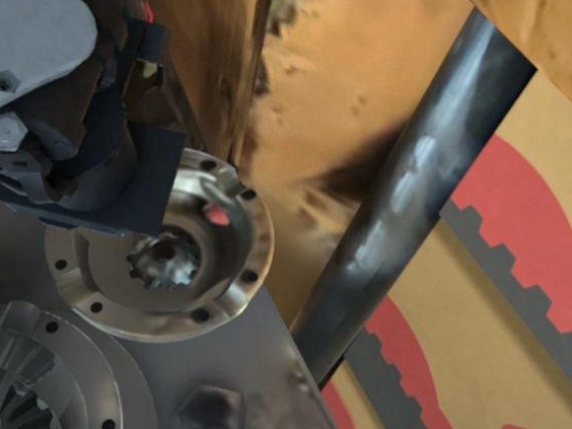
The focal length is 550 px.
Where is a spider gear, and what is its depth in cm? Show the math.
Pixel: (145, 272)
Endpoints: (130, 272), (196, 252)
Size in the image = √((196 - 130)² + (272 - 252)²) = 69 px
Actual size ≈ 5.5 cm
Depth = focal length · actual size / size in the image = 550 · 5.5 / 69 = 43.8 cm
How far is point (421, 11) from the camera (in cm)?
58.8
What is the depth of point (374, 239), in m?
0.727
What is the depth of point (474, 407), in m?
0.586
